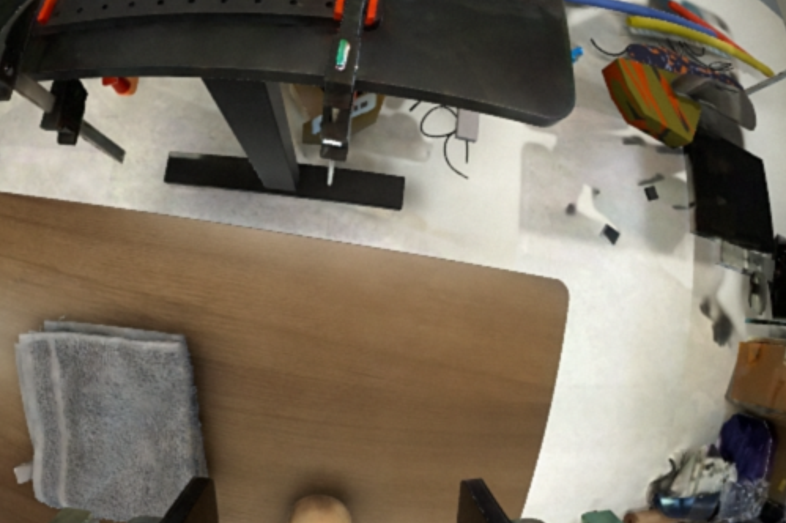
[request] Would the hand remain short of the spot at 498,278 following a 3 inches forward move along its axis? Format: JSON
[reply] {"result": true}
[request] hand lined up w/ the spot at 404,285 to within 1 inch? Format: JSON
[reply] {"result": false}
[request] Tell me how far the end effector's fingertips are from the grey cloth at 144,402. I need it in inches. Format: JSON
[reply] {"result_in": 8.2}
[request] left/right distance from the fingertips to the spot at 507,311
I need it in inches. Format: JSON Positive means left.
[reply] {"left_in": -5.4}
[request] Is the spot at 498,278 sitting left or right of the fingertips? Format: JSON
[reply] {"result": "right"}
